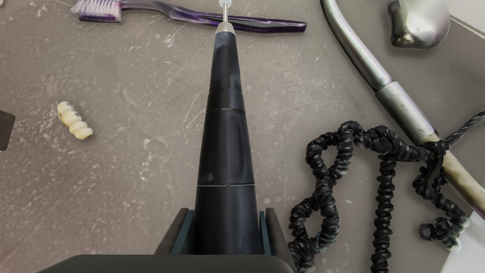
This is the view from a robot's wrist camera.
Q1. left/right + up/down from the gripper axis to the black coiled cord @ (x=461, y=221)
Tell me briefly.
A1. It's 14.9 centimetres right and 2.3 centimetres down.

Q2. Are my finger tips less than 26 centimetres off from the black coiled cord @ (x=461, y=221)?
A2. yep

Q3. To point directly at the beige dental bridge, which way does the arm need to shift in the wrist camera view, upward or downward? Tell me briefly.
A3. Up in the wrist-cam view.

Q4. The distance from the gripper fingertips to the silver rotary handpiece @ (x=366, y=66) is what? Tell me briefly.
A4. It measures 15.7 centimetres.

